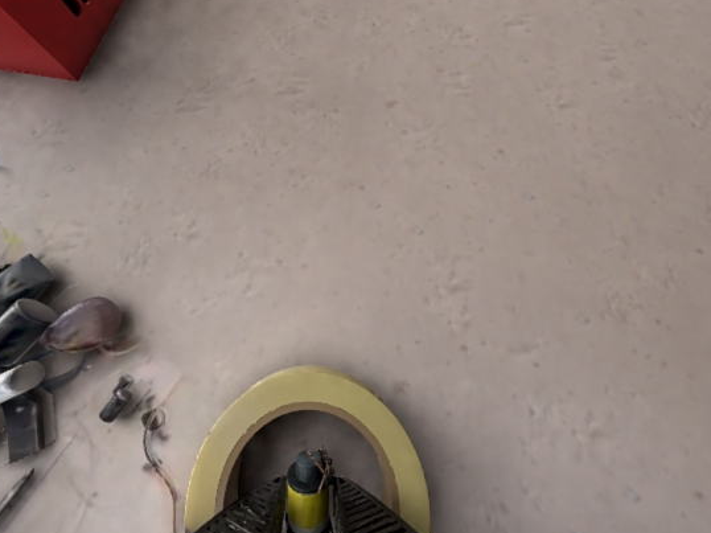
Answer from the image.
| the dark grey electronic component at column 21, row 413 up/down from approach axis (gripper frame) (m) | up 0.022 |
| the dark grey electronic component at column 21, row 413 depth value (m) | 0.150 |
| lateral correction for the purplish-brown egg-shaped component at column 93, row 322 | left |
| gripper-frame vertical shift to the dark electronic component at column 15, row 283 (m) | up 0.083 |
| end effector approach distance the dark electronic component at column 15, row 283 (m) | 0.023 |
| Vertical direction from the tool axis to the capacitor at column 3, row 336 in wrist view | up |
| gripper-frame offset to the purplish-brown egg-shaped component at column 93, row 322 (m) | left 0.111, then up 0.064, then forward 0.019 |
